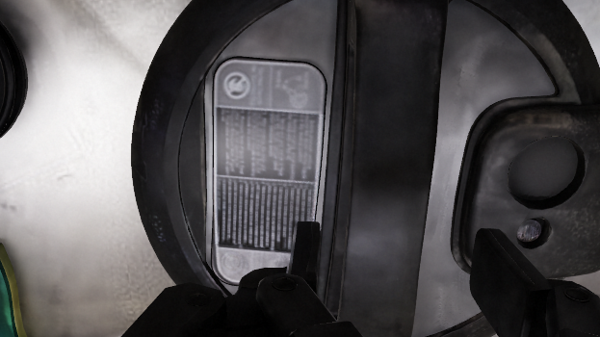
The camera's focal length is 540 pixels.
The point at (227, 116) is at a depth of 0.232 metres.
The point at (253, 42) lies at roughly 0.223 metres from the camera.
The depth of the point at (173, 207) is 0.247 metres.
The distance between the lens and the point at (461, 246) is 0.243 metres.
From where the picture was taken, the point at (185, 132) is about 0.235 metres away.
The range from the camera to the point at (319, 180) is 0.238 metres.
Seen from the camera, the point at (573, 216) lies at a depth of 0.233 metres.
